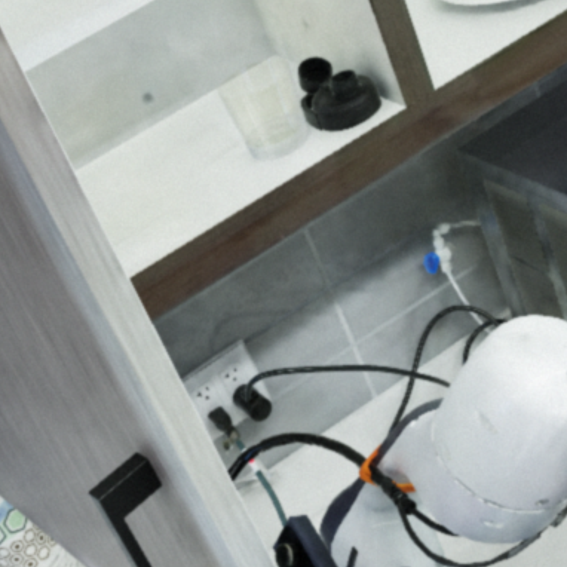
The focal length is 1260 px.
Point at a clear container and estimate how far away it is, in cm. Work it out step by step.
Location: (254, 110)
Edges: (249, 65), (279, 157)
Span in pixels = sqrt((279 - 249)**2 + (157 - 65)**2) = 97 px
True span ~ 11.0 cm
Depth = focal length * true span / span in pixels = 1260 * 11.0 / 97 = 142.9 cm
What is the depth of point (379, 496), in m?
1.069
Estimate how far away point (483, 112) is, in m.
1.380
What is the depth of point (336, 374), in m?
1.815
